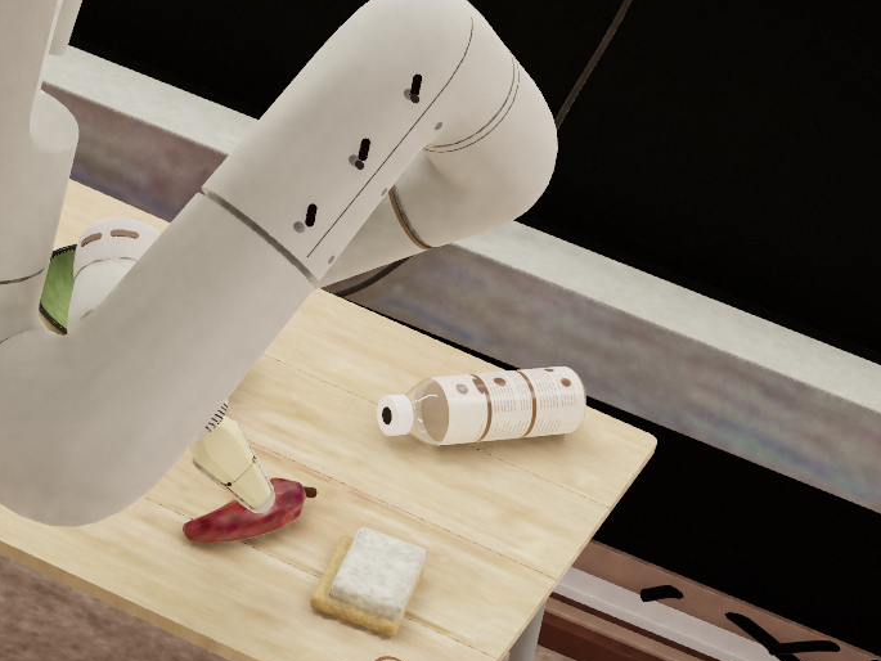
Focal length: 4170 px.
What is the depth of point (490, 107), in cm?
312.3
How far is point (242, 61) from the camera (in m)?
4.43
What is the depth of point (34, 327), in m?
3.11
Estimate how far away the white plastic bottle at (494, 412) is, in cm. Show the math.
Physical span: about 6.2 cm
Opposite edges: (491, 373), (497, 439)
Apparent span = sqrt((497 - 491)^2 + (439 - 373)^2) = 66 px
Distance = focal length * physical span / apparent span = 4170 * 6.2 / 66 = 391.7 cm
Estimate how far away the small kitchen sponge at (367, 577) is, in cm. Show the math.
Physical span: about 8.0 cm
Opposite edges: (328, 563), (414, 595)
Apparent span = sqrt((414 - 328)^2 + (595 - 563)^2) = 92 px
Distance = focal length * physical span / apparent span = 4170 * 8.0 / 92 = 362.6 cm
